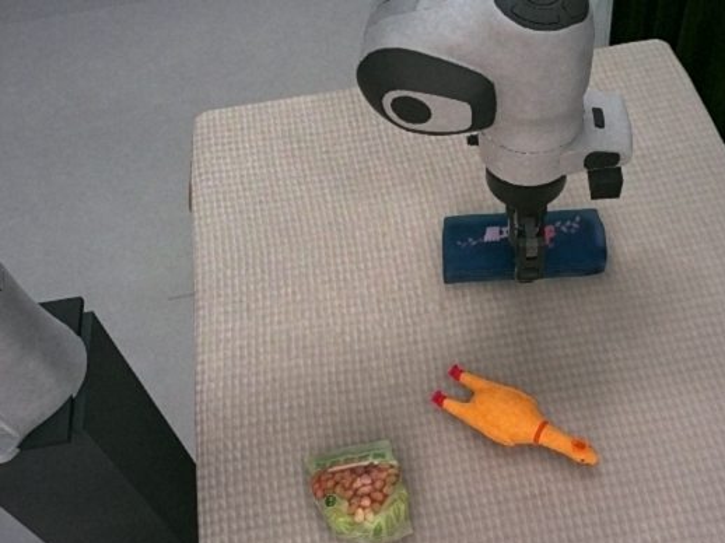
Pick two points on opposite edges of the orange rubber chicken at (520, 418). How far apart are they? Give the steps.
Actual span ≈ 4.9 cm
Opposite edges: (505, 445), (532, 399)
Apparent span = √((532 − 505)² + (445 − 399)²) = 53 px
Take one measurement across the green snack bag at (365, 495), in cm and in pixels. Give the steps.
Actual span ≈ 7.6 cm
Opposite edges: (319, 507), (404, 485)
Apparent span = √((404 − 319)² + (507 − 485)²) = 88 px
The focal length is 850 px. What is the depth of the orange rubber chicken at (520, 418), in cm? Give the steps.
Depth = focal length × actual span / apparent span = 850 × 4.9 / 53 = 78.6 cm
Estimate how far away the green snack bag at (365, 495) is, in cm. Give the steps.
Depth = focal length × actual span / apparent span = 850 × 7.6 / 88 = 73.4 cm
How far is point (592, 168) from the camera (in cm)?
73.0
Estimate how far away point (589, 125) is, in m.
0.716
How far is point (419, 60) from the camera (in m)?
0.618
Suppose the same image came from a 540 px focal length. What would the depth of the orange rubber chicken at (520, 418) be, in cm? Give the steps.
Depth = focal length × actual span / apparent span = 540 × 4.9 / 53 = 49.9 cm
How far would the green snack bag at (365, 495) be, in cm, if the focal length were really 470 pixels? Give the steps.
Depth = focal length × actual span / apparent span = 470 × 7.6 / 88 = 40.6 cm
